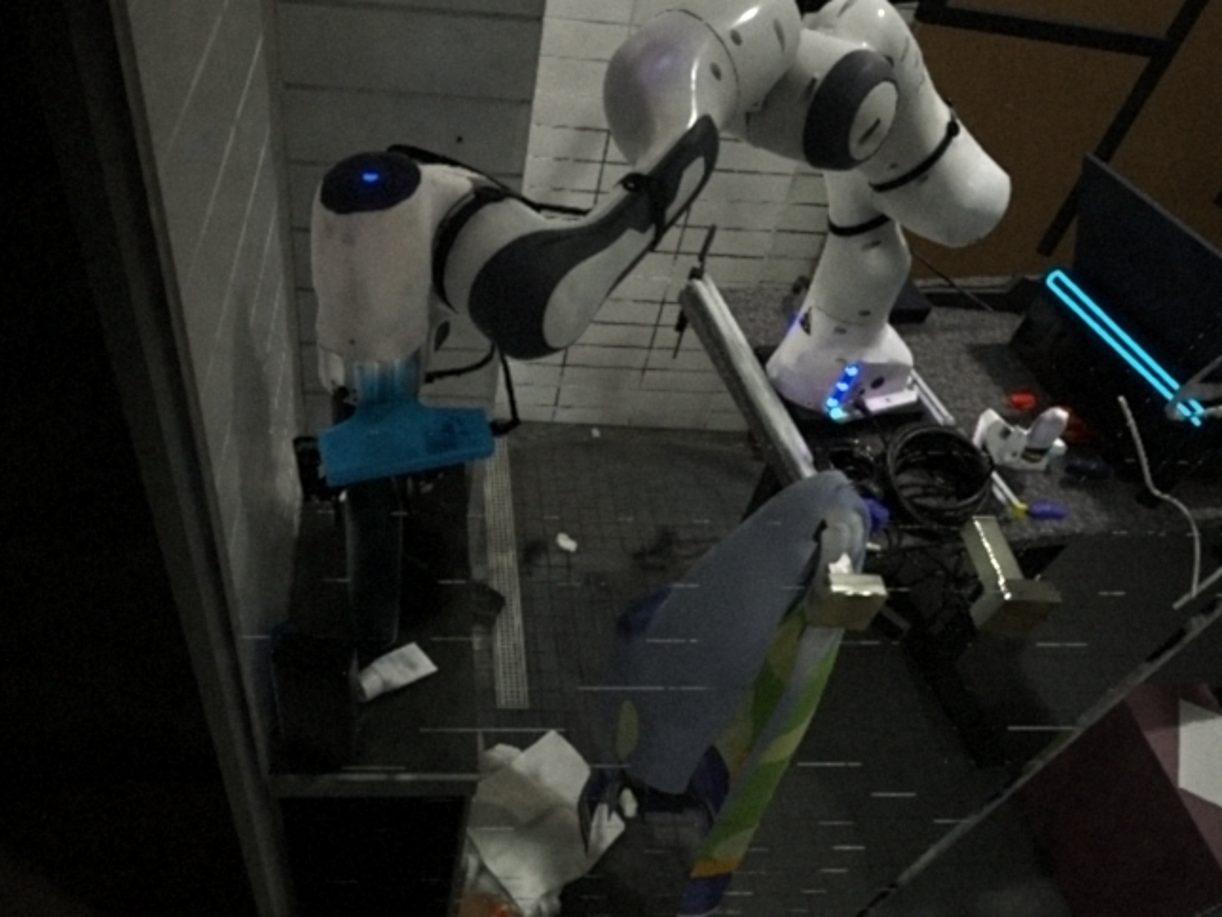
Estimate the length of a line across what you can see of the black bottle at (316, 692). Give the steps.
Physical size ≈ 7.4 cm
Edges: (275, 692), (358, 692)
Size in the image = 358 - 275 = 83 px
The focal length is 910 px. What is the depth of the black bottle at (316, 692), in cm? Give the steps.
Depth = focal length · physical size / size in the image = 910 · 7.4 / 83 = 81.1 cm
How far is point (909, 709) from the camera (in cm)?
214.3
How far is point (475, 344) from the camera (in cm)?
107.7
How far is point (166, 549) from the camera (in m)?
0.587
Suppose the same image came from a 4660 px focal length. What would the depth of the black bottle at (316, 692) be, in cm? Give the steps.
Depth = focal length · physical size / size in the image = 4660 · 7.4 / 83 = 415.5 cm
